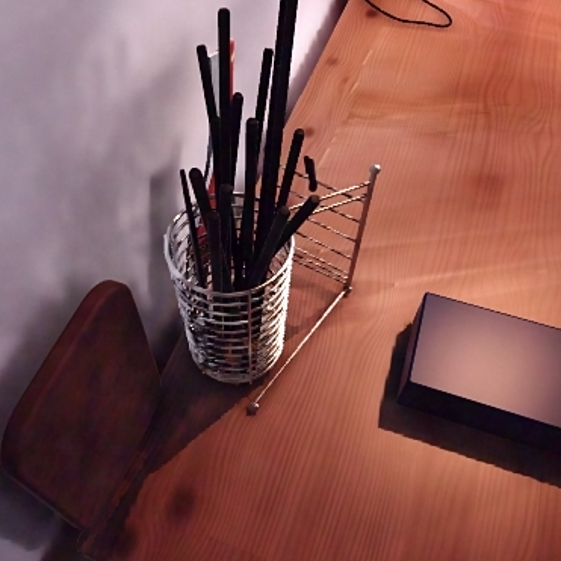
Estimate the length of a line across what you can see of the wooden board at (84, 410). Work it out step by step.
True span ≈ 12.0 cm
Edges: (40, 500), (136, 307)
Span in pixels = √((136 − 40)² + (500 − 307)²) = 216 px
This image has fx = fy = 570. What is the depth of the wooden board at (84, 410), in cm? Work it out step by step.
Depth = focal length × true span / span in pixels = 570 × 12.0 / 216 = 31.7 cm
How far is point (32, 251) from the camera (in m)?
0.296
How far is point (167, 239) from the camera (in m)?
0.380
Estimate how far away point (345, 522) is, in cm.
41.8
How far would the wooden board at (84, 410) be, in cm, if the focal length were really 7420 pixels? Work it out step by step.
Depth = focal length × true span / span in pixels = 7420 × 12.0 / 216 = 412.2 cm
